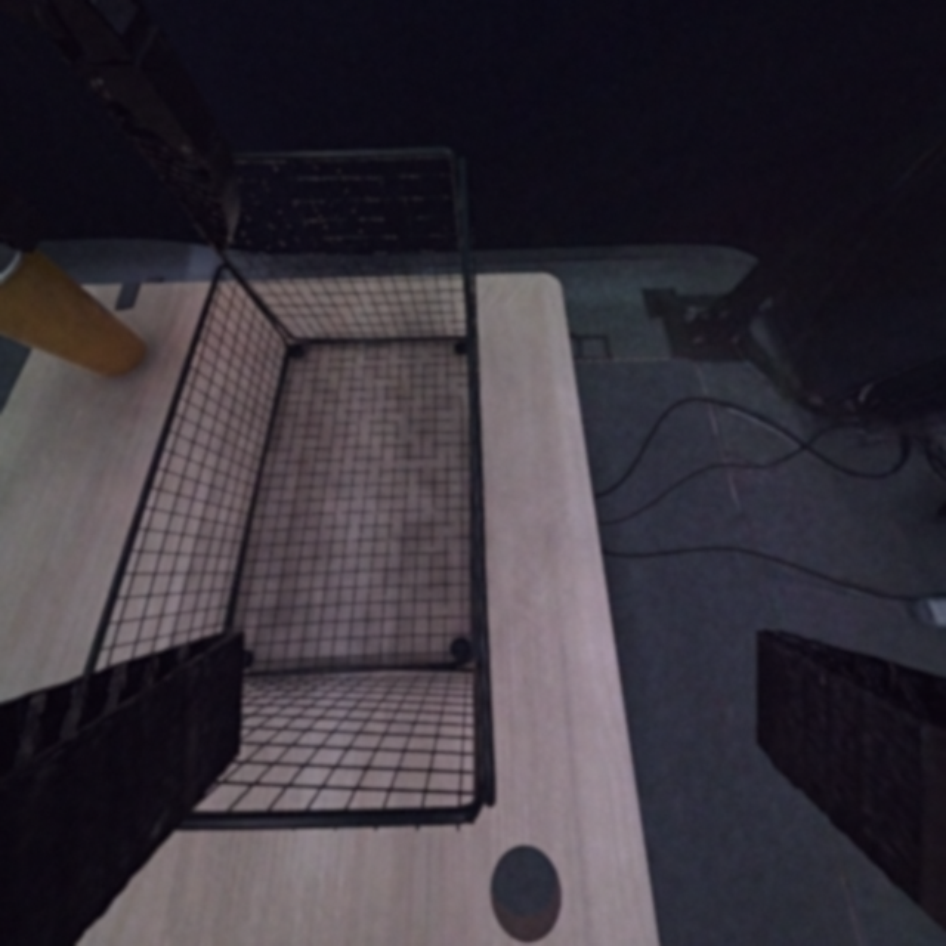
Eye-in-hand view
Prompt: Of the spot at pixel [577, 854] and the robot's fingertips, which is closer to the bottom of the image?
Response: The spot at pixel [577, 854]

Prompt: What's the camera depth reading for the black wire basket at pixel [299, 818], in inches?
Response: Approximately 3.7in

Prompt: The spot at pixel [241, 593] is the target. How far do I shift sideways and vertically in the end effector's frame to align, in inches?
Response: Left 7.8in, down 2.2in

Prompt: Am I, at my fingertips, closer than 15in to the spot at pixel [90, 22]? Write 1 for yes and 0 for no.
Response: 1

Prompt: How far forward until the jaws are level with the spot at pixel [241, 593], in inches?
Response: Approximately 6.7in

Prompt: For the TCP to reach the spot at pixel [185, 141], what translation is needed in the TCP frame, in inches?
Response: Left 5.0in, up 7.3in, forward 1.7in

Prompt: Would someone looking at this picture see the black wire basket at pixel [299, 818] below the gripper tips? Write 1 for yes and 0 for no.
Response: 1

